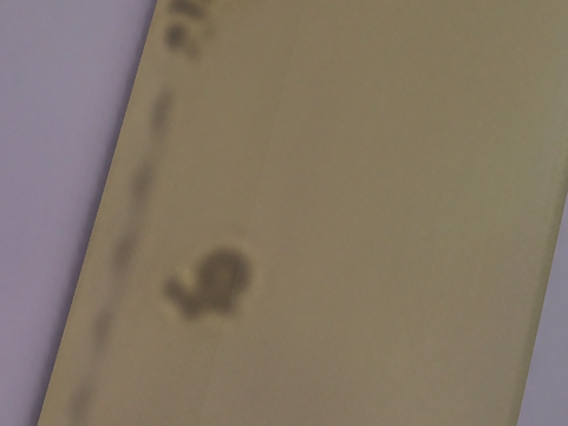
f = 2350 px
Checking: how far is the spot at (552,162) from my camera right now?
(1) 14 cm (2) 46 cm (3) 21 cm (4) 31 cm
(2) 46 cm
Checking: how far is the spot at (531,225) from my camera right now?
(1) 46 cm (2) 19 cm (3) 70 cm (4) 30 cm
(1) 46 cm
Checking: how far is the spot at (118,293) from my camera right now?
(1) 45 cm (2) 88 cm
(1) 45 cm
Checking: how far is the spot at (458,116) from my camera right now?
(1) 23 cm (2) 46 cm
(2) 46 cm
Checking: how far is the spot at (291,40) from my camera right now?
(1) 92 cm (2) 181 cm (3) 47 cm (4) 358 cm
(3) 47 cm
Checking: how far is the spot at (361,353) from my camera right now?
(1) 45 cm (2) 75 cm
(1) 45 cm
